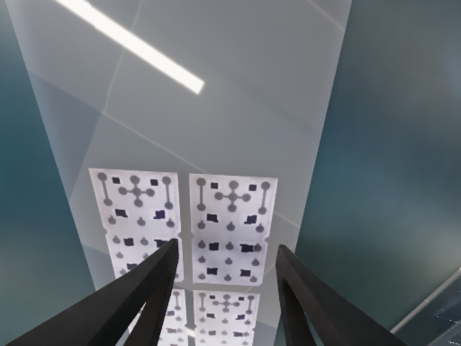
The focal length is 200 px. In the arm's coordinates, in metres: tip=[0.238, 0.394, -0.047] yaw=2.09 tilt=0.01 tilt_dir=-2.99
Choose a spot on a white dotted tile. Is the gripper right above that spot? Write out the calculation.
White dotted tile: at (237, 213)
Where the gripper would land: (228, 237)
Gap right in the image ≈ 0.004 m
Gap up in the image ≈ 0.016 m
Image right, in the arm's axes = (cos(yaw), sin(yaw)) = (cos(2.09), sin(2.09)) = (-0.496, 0.868)
Image up, in the arm's axes = (-sin(yaw), cos(yaw)) = (-0.868, -0.496)
Move = gap right × image right + gap up × image up = 0.004 × (-0.496, 0.868) + 0.016 × (-0.868, -0.496) = (-0.016, -0.004) m
Goal = tip + move = (0.238, 0.394) + (-0.016, -0.004) = (0.222, 0.390) m
Length of the move = √((-0.016)² + (-0.004)²) = 0.016 m
Lined up (within 0.02 m)? 0.016 < 0.02, so yes
